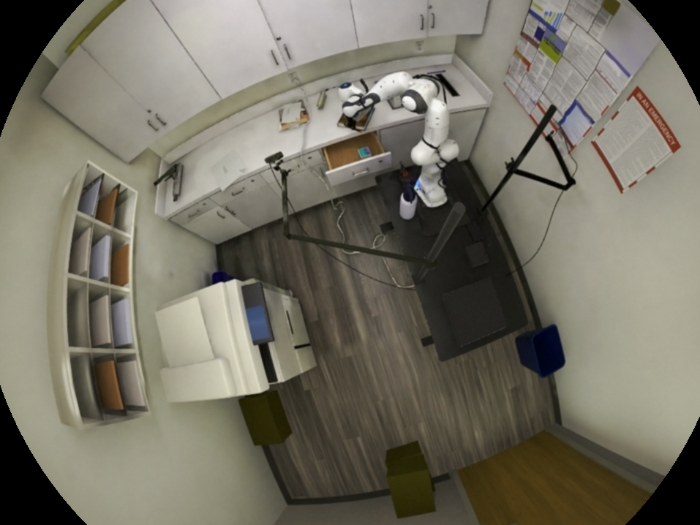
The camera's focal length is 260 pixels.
**What's the camera's distance to the storage furniture at <256, 180>? I need it in meters. Roughly is fine. Number only.**
1.8

**What's the camera's distance to the spot at <202, 210>? I need it in meters. Roughly is fine. Number only.**
1.8

**What's the camera's distance to the cabinet at <105, 115>? I need it in meters. Roughly is fine. Number only.**
0.9

**What's the camera's distance to the spot at <184, 238>? I need it in meters. Roughly is fine. Number only.**
2.0

**What's the camera's distance to the spot at <512, 84>? I need it in meters. Roughly is fine. Number only.**
1.2

**What's the camera's distance to the spot at <330, 372>? I need it in meters. Roughly is fine. Number only.**
2.1

**Please tell me whether the spot at <509, 160> or the spot at <239, 243> is farther from the camera.**
spot at <239, 243>

**Quick check: how far is the spot at <512, 84> from the storage furniture at <256, 180>? I need it in meters. Roughly is fine. Number only.**
1.9

